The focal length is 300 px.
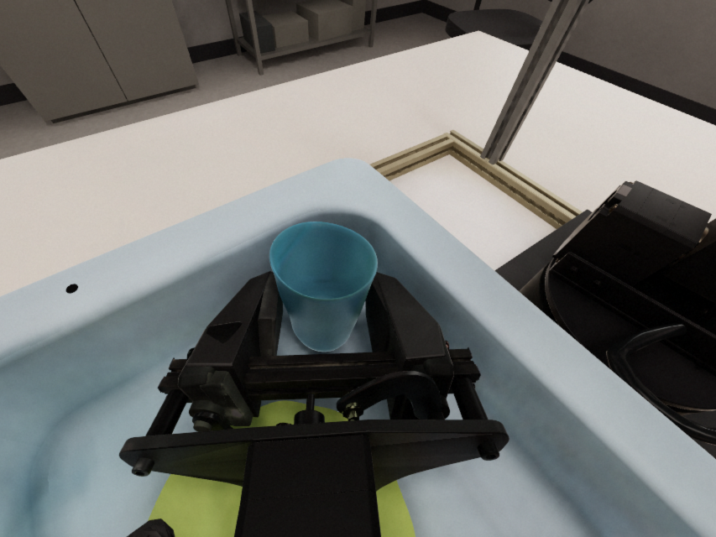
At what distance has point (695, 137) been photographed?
47.6 centimetres

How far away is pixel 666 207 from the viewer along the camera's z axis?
0.147 metres

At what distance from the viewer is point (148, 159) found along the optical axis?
1.198 ft

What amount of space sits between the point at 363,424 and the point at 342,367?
0.079 feet

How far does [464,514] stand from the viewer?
0.113 metres

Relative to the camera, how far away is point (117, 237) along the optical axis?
0.290 meters

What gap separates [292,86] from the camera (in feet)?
1.641

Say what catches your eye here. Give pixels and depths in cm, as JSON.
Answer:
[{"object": "blue cup", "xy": [312, 258], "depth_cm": 12.9}]

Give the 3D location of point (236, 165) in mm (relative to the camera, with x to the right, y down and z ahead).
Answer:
(-157, -130, 370)

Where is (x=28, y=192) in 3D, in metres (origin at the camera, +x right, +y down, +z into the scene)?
(-0.382, -0.088, 0.316)

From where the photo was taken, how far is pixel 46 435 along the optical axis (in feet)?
0.339

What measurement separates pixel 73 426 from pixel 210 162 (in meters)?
0.336

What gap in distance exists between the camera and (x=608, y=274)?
0.163 meters

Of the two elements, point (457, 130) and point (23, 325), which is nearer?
point (23, 325)

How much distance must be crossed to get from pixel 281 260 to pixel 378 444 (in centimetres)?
7.0

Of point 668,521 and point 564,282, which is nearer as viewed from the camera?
point 668,521

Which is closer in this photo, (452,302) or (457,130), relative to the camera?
(452,302)

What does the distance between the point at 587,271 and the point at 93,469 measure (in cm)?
24.1
